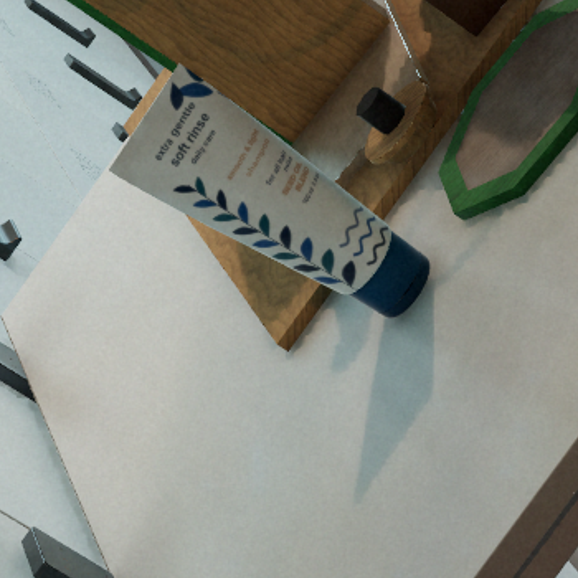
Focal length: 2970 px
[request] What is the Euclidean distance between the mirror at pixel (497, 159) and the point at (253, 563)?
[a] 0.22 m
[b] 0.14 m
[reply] a
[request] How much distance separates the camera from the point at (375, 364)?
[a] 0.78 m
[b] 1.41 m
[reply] b
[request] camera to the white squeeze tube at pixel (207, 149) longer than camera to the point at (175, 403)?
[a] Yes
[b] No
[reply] b
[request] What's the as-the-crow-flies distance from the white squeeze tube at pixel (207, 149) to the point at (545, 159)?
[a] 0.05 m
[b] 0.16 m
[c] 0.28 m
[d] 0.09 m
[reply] b
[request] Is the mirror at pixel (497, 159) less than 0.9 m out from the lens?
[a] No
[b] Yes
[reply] a
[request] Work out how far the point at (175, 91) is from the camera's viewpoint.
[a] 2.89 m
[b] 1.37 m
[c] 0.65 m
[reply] b
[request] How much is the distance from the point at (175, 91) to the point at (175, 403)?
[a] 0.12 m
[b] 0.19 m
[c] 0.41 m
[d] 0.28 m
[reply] d
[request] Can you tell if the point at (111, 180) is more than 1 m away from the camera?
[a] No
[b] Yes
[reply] b
